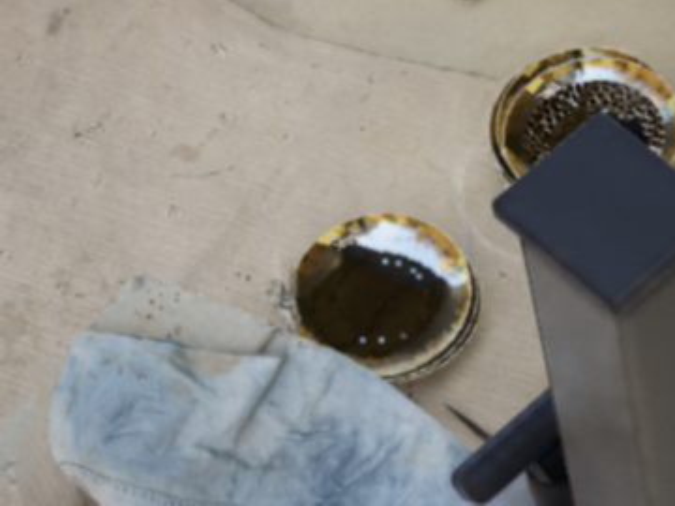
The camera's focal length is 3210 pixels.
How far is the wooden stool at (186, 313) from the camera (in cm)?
336.7
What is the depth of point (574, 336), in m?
2.288
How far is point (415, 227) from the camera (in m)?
3.655
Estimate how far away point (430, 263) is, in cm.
364.2
